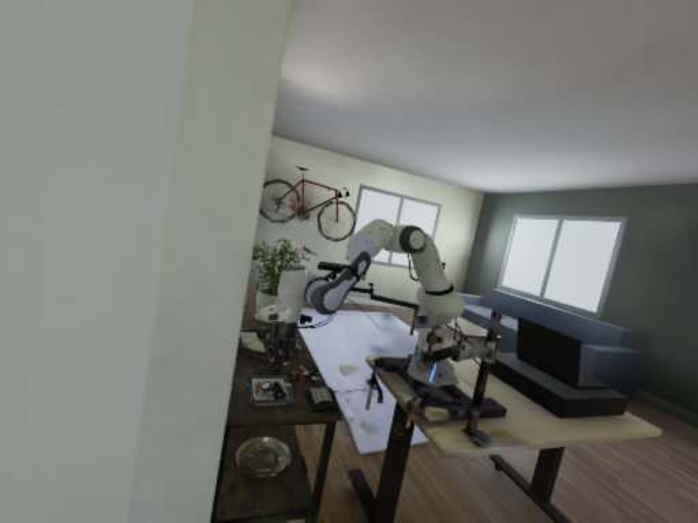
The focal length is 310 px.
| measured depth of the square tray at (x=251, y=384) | 1.04 m |
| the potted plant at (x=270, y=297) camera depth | 1.68 m |
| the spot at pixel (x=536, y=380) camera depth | 1.50 m |
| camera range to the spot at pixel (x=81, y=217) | 0.43 m |
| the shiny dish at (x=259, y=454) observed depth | 1.22 m |
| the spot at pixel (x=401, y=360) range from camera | 1.54 m |
